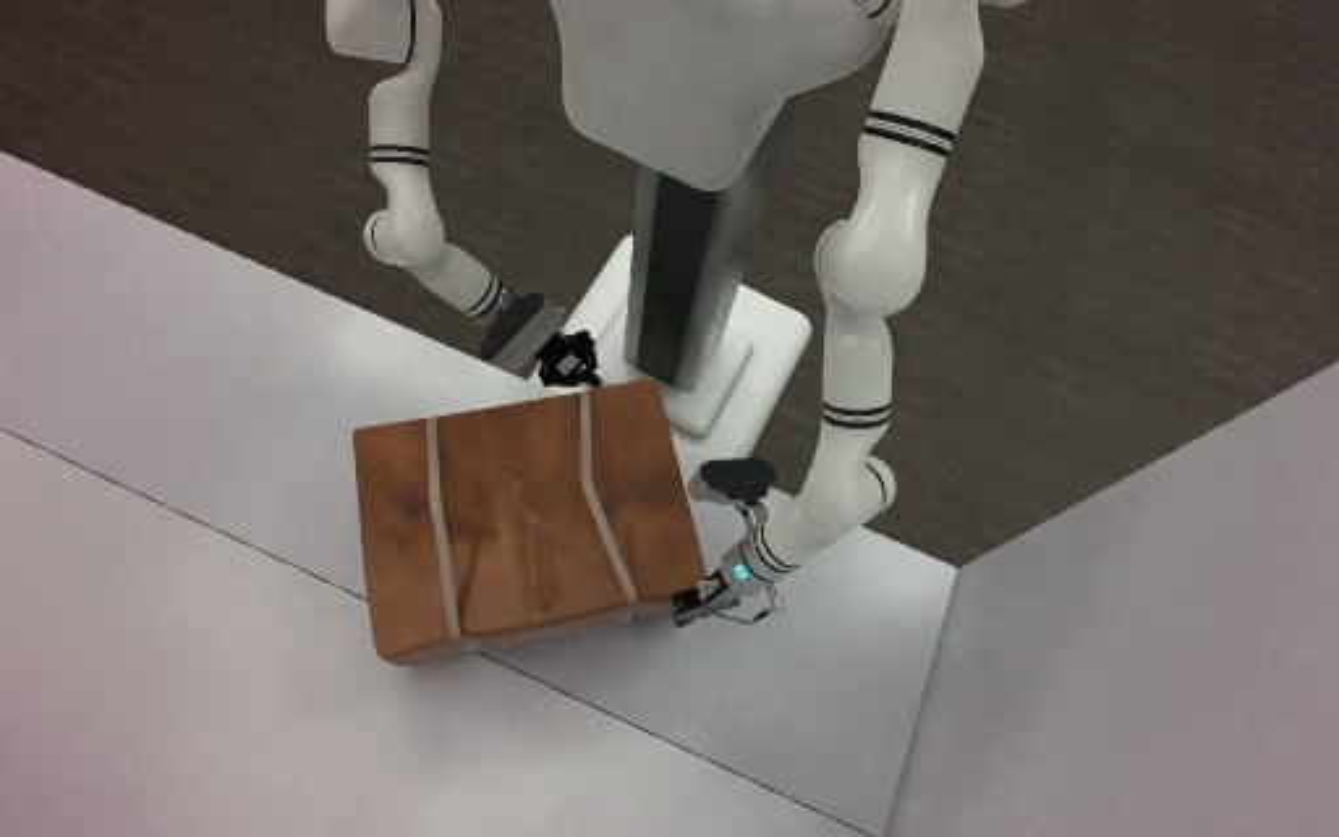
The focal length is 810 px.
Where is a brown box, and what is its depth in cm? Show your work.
Location: (482, 482)
Edges: (505, 405), (545, 637)
Size in pixels = √((545 − 505)² + (637 − 405)²) = 235 px
Actual size ≈ 29.1 cm
Depth = focal length × actual size / size in pixels = 810 × 29.1 / 235 = 100.3 cm
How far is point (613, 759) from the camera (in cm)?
102.4
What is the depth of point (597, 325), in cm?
178.3
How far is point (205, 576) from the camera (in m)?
1.067
